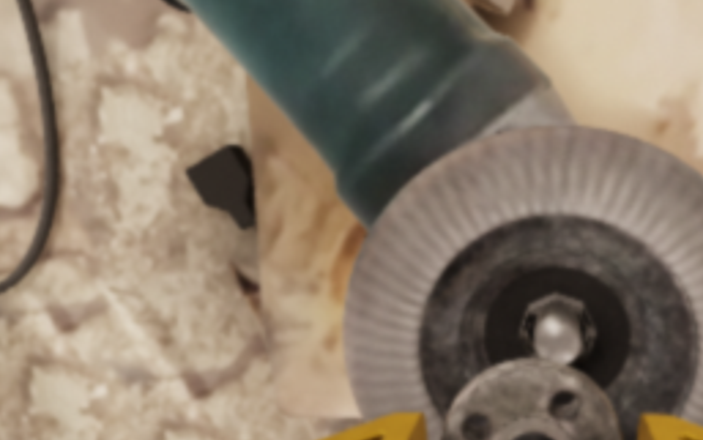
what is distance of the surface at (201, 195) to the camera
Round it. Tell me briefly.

Its depth is about 0.38m.

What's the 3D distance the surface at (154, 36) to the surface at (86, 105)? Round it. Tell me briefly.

Around 0.06m, point to point.

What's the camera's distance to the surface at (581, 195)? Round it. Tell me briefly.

That's 0.10m.

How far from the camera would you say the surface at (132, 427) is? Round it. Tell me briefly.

Around 0.44m.

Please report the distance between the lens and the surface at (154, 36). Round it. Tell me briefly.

It's about 0.39m away.

